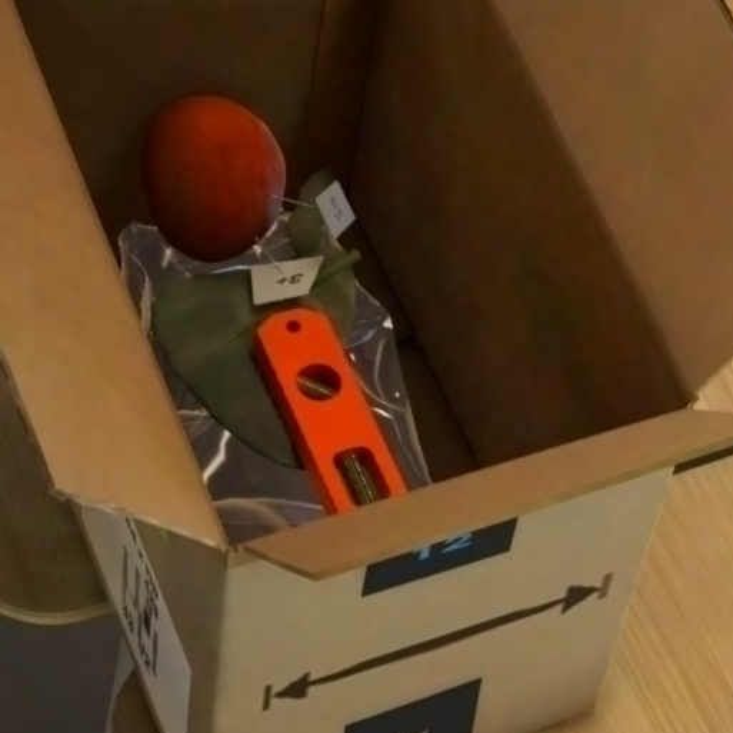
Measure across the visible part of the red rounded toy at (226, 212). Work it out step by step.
True size ≈ 7.1 cm
Endpoints: (194, 259), (277, 142)
Size in the image = √((277 − 194)² + (259 − 142)²) = 143 px
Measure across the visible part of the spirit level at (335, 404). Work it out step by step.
True size ≈ 3.9 cm
Endpoints: (288, 426), (362, 392)
Size in the image = √((362 − 288)² + (426 − 392)²) = 81 px
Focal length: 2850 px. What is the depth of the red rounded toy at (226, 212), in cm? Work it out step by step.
Depth = focal length × true size ÷ size in the image = 2850 × 7.1 ÷ 143 = 141.5 cm
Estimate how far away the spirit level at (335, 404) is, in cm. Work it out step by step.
Depth = focal length × true size ÷ size in the image = 2850 × 3.9 ÷ 81 = 137.2 cm
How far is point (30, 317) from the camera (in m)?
1.10
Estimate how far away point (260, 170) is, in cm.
138.6
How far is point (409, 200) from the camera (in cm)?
145.3
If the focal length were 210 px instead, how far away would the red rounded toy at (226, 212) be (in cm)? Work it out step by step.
Depth = focal length × true size ÷ size in the image = 210 × 7.1 ÷ 143 = 10.4 cm
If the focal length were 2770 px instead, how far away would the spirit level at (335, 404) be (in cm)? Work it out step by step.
Depth = focal length × true size ÷ size in the image = 2770 × 3.9 ÷ 81 = 133.4 cm
